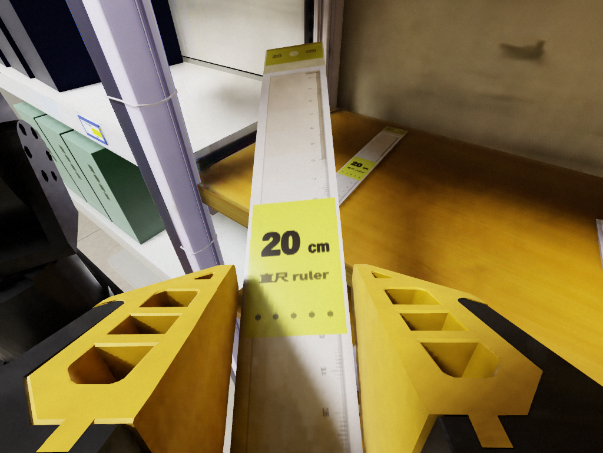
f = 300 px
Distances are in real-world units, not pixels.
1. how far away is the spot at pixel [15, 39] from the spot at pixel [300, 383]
around 32.4 inches
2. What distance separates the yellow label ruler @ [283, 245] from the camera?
around 4.2 inches
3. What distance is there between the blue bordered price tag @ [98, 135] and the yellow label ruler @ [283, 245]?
around 19.5 inches
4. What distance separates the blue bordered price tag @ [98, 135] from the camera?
around 18.2 inches
